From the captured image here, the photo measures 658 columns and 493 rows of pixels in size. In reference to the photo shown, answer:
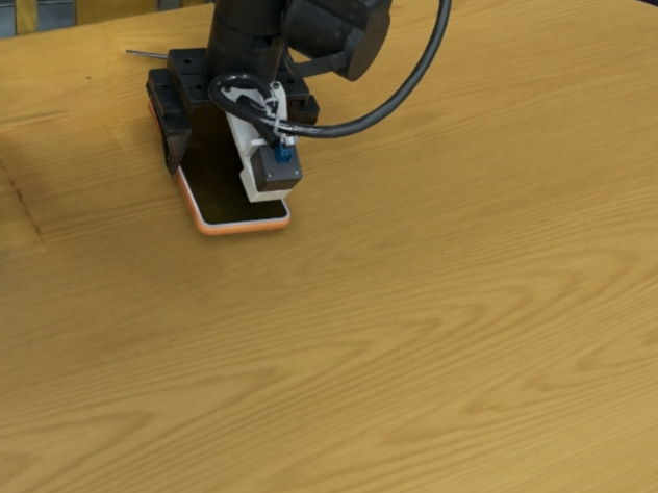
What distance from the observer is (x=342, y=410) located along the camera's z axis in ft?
2.83

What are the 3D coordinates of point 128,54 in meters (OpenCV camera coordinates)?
(-0.190, -0.182, 1.133)

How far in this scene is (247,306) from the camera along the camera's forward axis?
922mm

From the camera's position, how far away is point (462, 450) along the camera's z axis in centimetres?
85.5

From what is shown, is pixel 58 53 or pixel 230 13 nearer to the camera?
pixel 230 13

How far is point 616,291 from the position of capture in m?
1.01

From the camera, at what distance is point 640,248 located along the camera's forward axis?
1.06 metres

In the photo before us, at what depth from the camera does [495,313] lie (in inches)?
37.93

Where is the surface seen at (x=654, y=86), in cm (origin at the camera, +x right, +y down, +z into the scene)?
(34.2, -16.8, 125.3)

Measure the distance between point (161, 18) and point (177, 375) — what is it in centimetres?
46.1

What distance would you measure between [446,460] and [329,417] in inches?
3.47

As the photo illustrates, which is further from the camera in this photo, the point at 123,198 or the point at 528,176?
the point at 528,176

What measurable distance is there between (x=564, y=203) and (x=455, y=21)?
29.2 cm

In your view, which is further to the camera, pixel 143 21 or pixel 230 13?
pixel 143 21

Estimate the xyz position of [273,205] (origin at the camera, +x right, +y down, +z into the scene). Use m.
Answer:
(-0.046, -0.034, 0.990)

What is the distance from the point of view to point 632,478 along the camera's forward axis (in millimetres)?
863

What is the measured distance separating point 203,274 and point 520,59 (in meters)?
0.48

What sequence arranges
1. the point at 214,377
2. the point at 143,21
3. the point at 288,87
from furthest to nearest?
the point at 143,21 → the point at 288,87 → the point at 214,377

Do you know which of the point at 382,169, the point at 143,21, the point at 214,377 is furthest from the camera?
the point at 143,21

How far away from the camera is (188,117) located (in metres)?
1.04

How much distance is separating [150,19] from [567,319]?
512 millimetres

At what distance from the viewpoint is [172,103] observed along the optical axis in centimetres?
93.3

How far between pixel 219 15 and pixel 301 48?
0.07 meters
